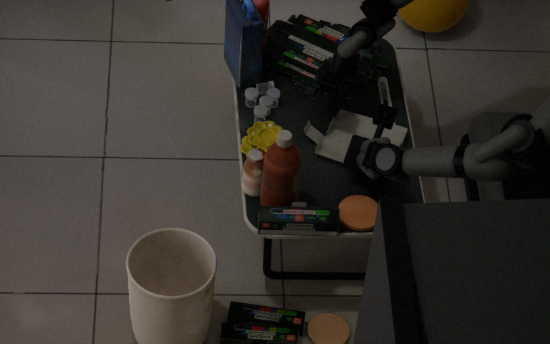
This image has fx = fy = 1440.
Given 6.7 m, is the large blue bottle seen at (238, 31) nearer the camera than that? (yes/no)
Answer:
yes
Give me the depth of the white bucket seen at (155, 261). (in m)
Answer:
2.97
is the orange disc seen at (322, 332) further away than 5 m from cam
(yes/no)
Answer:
no
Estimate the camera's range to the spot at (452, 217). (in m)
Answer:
2.51
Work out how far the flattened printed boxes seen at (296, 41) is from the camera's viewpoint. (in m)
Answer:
3.26
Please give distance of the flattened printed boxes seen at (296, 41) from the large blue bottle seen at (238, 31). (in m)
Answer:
0.24
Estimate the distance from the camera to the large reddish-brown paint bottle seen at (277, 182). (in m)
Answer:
2.83
